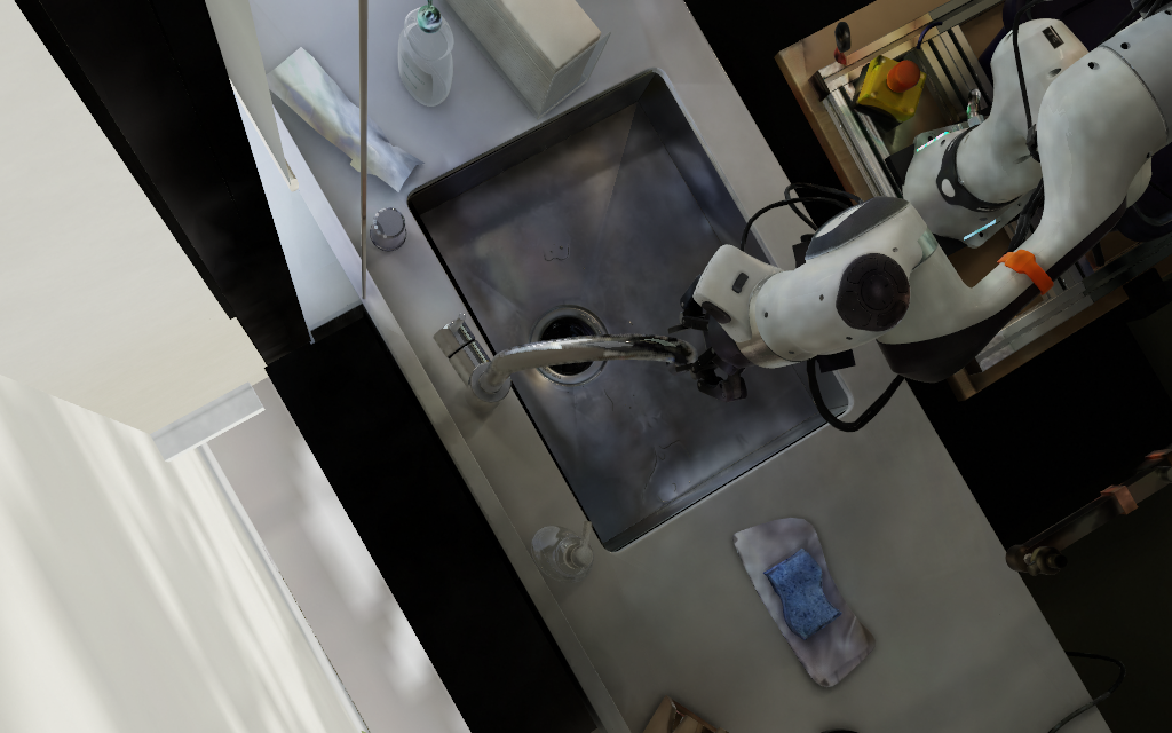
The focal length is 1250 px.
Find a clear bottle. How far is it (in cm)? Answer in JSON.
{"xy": [429, 56], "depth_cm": 155.0}
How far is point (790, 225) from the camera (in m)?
1.792
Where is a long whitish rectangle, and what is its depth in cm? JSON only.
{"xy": [297, 75], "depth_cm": 166.9}
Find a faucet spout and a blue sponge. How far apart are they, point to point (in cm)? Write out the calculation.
Faucet spout: at (666, 351), depth ~ 135.9 cm
Blue sponge: at (799, 607), depth ~ 169.9 cm
Difference across the image ~ 39.8 cm
Depth difference = 169.9 - 135.9 = 34.0 cm
Total distance = sqrt(difference across the image**2 + depth difference**2) = sqrt(39.8**2 + 34.0**2) = 52.3 cm
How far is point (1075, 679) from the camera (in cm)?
178.2
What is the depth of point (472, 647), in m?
1.645
